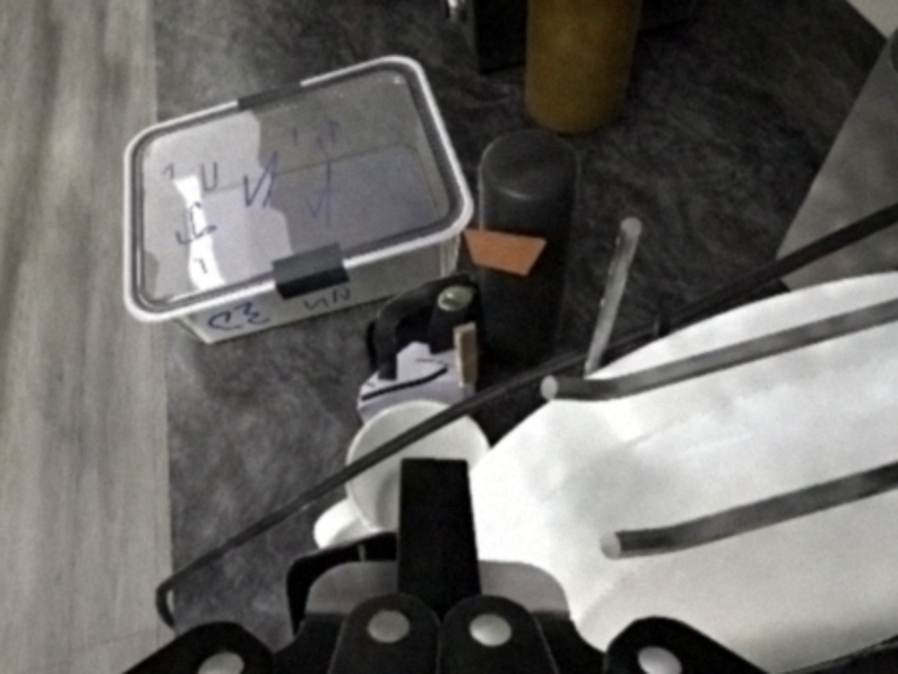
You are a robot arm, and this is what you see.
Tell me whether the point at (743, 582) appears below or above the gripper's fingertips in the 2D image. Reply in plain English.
In the 2D image, the point at (743, 582) is below the gripper's fingertips.

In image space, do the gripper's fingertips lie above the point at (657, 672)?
Yes.

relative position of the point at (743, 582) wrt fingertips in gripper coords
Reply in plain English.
3.9 inches right, 2.7 inches down and 2.2 inches forward in the gripper frame.

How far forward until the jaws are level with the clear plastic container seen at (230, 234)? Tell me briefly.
Approximately 15.5 inches.

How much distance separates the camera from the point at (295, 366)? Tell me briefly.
20.5 inches or so.

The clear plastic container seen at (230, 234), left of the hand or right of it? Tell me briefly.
Confirmed: left.

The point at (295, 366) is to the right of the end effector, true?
no

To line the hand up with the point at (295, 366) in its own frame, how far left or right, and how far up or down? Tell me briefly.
It's 3.9 inches left and 5.0 inches down.

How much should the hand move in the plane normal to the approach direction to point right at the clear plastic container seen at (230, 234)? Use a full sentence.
It's 5.8 inches left and 0.9 inches down in the gripper's frame.

